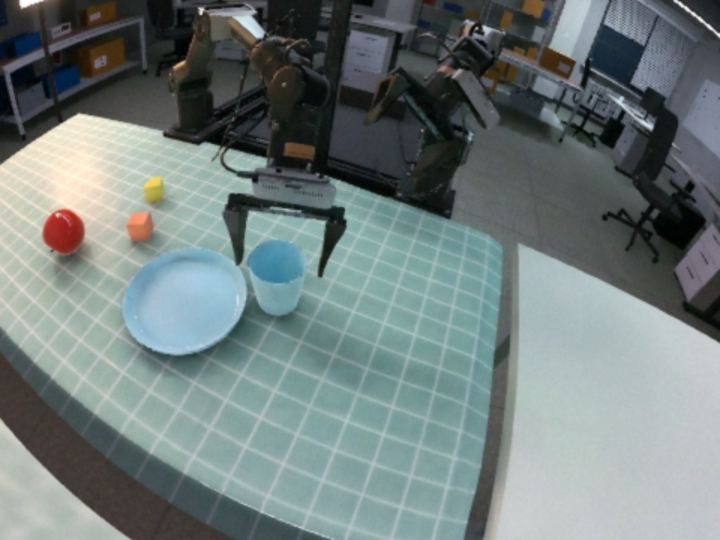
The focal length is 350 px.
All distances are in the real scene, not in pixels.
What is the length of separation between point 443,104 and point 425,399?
381mm

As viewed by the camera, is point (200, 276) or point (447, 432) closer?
point (447, 432)

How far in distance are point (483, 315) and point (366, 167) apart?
0.46 meters

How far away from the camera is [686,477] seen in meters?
0.35

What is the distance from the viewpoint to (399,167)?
84.7 cm

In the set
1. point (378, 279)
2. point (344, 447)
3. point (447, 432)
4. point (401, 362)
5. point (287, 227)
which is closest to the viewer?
point (344, 447)

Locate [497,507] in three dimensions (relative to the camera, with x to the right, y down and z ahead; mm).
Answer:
(171, 296, 344)

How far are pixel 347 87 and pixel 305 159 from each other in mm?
794

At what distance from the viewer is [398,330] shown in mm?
488

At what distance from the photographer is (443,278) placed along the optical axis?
0.57 m

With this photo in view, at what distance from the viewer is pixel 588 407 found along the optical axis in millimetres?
447

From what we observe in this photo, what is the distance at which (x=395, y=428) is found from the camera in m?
0.39

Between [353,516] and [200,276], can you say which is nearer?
[353,516]

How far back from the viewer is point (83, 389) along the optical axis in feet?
1.08

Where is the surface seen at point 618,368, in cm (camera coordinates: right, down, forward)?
(47.9, 18.1, 50.9)

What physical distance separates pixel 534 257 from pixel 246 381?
23.59 inches

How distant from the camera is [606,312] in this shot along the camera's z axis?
60.4 cm

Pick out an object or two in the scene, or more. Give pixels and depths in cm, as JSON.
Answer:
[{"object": "red apple", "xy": [62, 231], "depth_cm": 41.5}, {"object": "orange cube", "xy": [143, 230], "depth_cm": 49.9}, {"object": "blue cup", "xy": [272, 263], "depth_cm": 47.3}, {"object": "blue plate", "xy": [159, 317], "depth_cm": 42.3}]
